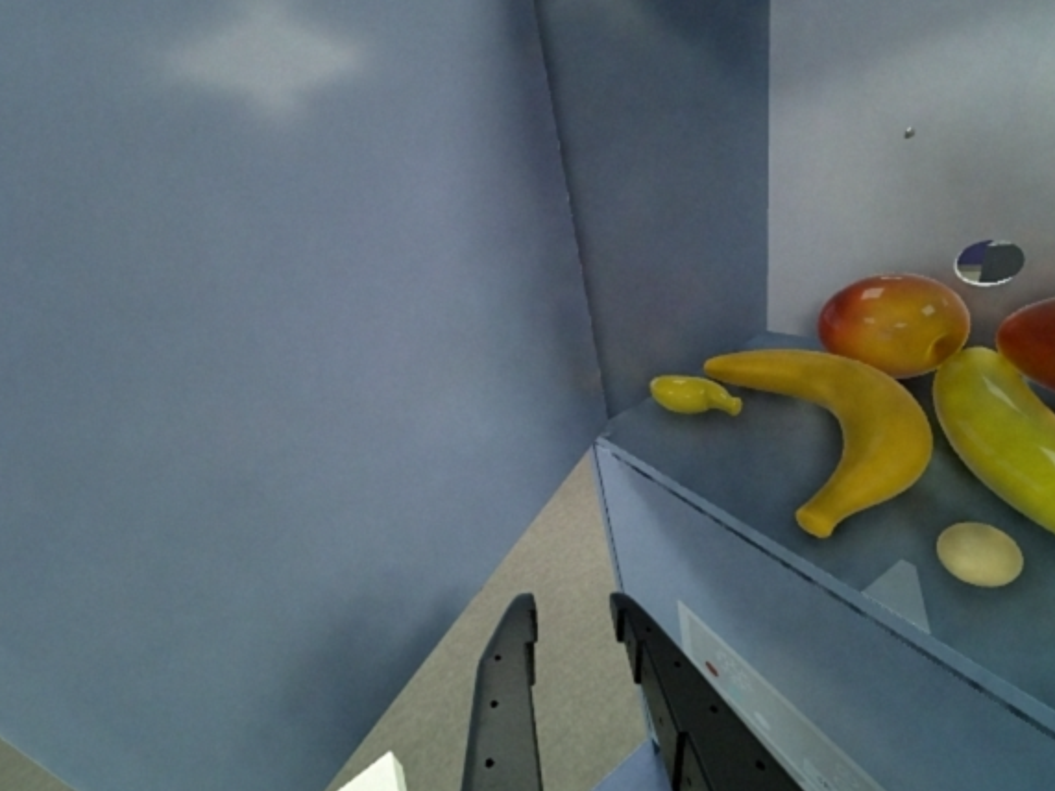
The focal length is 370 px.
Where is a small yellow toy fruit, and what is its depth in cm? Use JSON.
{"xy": [703, 396], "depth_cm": 26.3}
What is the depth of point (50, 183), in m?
0.077
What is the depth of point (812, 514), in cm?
16.5
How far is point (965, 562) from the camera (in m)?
0.134
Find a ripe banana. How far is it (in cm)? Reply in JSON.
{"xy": [884, 431], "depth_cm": 17.9}
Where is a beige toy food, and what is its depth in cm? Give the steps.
Location: (987, 564)
Edge pixels: (980, 523), (980, 585)
Apparent size = 585 − 523 = 62 px
True size ≈ 2.2 cm
Distance from the camera = focal length × true size ÷ apparent size = 370 × 2.2 ÷ 62 = 13.1 cm
